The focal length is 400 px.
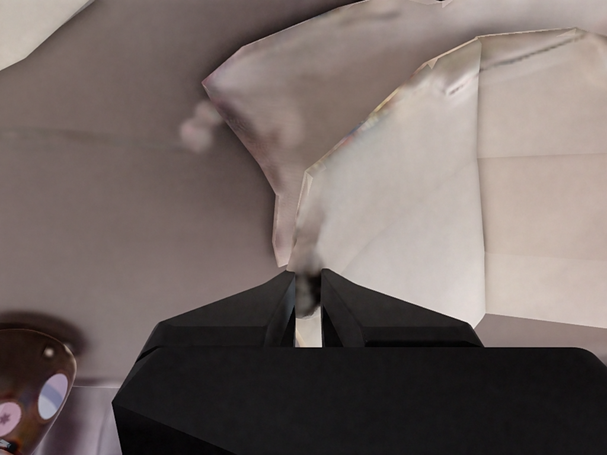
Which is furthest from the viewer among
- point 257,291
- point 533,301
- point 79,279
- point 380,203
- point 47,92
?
point 79,279

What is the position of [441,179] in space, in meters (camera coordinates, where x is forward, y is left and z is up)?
(0.191, -0.067, 0.023)

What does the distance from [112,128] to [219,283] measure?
136mm

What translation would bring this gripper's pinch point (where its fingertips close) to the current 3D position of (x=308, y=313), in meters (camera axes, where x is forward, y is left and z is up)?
(-0.006, 0.000, -0.009)

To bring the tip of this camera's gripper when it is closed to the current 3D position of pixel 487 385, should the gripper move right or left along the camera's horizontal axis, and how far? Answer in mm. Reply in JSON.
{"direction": "right", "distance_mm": 23}

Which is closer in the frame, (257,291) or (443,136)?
(257,291)

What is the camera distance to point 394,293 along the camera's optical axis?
185mm

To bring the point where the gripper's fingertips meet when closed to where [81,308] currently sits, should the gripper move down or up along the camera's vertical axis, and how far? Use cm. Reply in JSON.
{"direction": "down", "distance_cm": 4.4}

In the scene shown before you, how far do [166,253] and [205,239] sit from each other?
1.26 inches

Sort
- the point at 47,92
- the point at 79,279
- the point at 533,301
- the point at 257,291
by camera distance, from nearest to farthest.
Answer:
the point at 257,291 → the point at 47,92 → the point at 533,301 → the point at 79,279

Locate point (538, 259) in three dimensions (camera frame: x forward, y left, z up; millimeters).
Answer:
(214, -127, -17)

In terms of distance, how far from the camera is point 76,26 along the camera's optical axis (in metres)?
0.188

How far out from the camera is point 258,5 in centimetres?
18.7

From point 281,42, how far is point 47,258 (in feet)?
0.729

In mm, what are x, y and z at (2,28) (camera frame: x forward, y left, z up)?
(167, 127, 84)

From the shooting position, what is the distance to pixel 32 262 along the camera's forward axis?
0.281 meters

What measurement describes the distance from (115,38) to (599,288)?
0.912 feet

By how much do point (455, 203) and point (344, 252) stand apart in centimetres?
8.3

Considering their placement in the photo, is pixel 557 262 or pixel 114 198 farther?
pixel 114 198

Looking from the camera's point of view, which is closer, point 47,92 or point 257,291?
point 257,291

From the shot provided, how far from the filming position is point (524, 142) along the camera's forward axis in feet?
0.626

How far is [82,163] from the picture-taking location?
23.4 cm

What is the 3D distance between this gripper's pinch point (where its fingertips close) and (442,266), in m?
0.094

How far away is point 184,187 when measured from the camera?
248mm

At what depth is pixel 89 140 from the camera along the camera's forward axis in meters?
0.225

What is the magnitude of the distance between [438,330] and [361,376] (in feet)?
0.051

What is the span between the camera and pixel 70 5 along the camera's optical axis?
0.539ft
